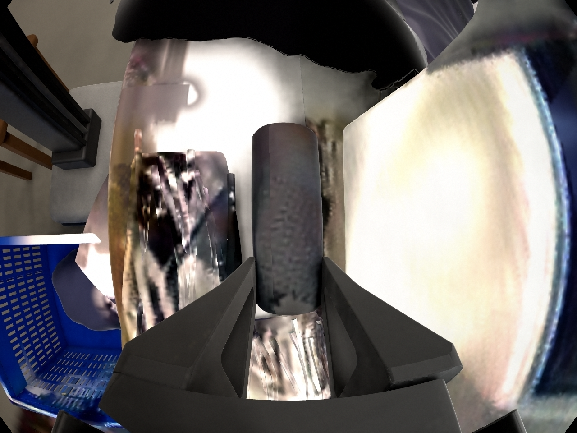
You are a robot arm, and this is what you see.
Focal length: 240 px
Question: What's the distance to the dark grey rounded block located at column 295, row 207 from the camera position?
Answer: 10.2 cm

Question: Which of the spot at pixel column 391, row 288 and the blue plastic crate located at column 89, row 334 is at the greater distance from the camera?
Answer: the blue plastic crate located at column 89, row 334

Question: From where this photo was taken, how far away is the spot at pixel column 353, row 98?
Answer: 16.9 cm

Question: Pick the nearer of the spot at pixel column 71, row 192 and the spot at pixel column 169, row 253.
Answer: the spot at pixel column 169, row 253

